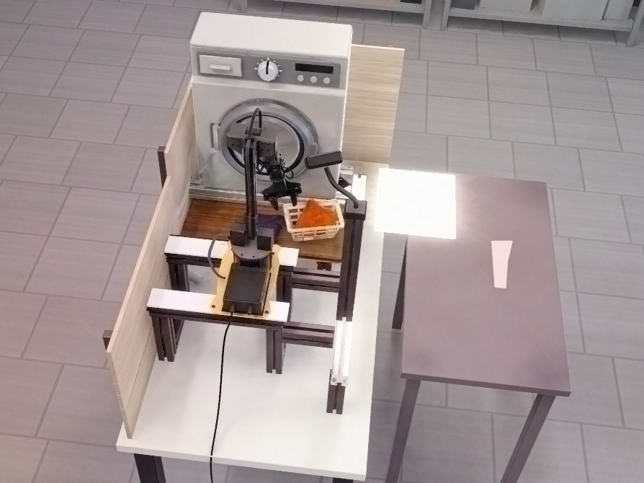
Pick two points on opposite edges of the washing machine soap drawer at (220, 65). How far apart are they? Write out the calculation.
True size ≈ 9.9 cm
Endpoints: (200, 63), (241, 67)
Size in the image = √((241 − 200)² + (67 − 63)²) = 41 px
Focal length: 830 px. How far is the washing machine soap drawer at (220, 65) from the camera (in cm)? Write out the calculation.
Depth = focal length × true size / size in the image = 830 × 9.9 / 41 = 200.4 cm
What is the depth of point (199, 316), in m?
1.904
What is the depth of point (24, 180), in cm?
360.6
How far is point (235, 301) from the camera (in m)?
1.867
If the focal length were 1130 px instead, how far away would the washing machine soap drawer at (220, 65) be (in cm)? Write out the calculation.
Depth = focal length × true size / size in the image = 1130 × 9.9 / 41 = 272.9 cm
